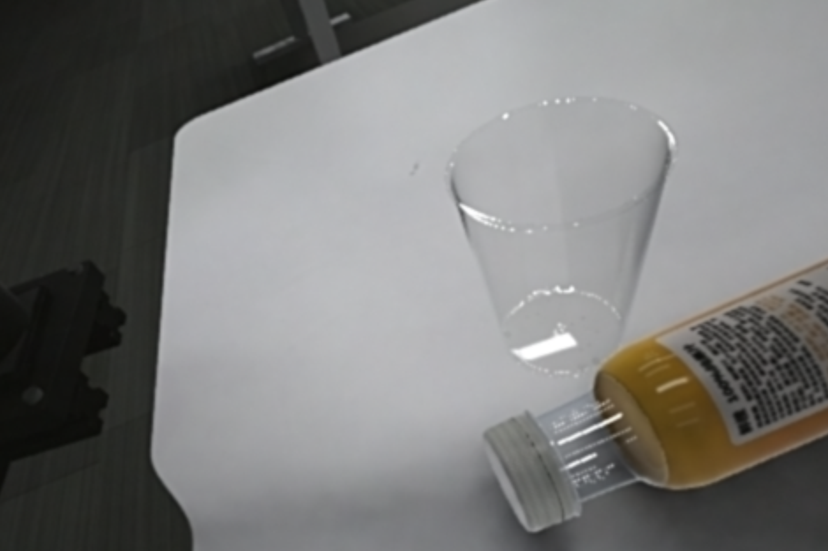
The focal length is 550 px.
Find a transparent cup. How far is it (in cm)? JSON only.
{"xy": [603, 175], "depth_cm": 22.3}
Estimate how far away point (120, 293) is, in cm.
174.5
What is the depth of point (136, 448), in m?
1.30
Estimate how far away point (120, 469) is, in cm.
127.4
